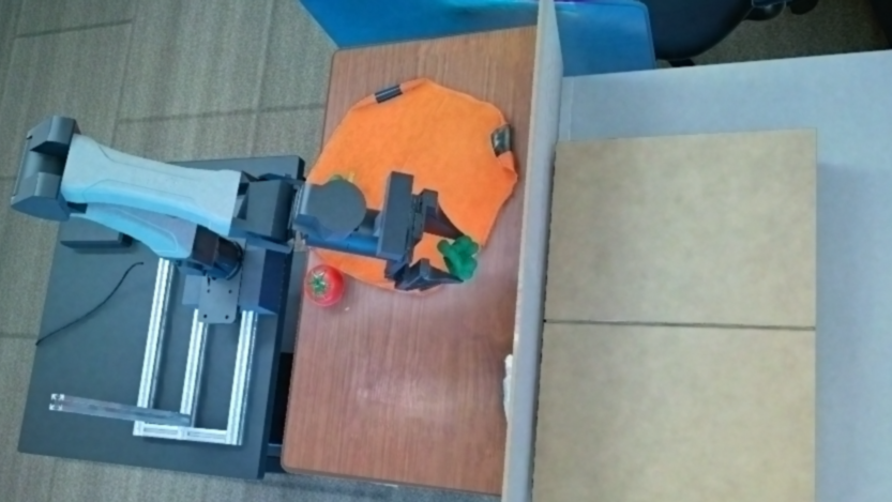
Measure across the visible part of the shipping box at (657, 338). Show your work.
Real size ≈ 32.0 cm
Endpoints: (543, 338), (815, 339)
Apparent size = √((815 − 543)² + (339 − 338)²) = 272 px
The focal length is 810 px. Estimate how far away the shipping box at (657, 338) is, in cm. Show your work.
Distance from the camera = focal length × real size / apparent size = 810 × 32.0 / 272 = 95.3 cm
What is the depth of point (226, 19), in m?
2.378
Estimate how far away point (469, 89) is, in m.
1.175
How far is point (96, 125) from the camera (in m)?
2.475
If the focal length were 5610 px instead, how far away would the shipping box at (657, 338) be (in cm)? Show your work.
Distance from the camera = focal length × real size / apparent size = 5610 × 32.0 / 272 = 660.0 cm
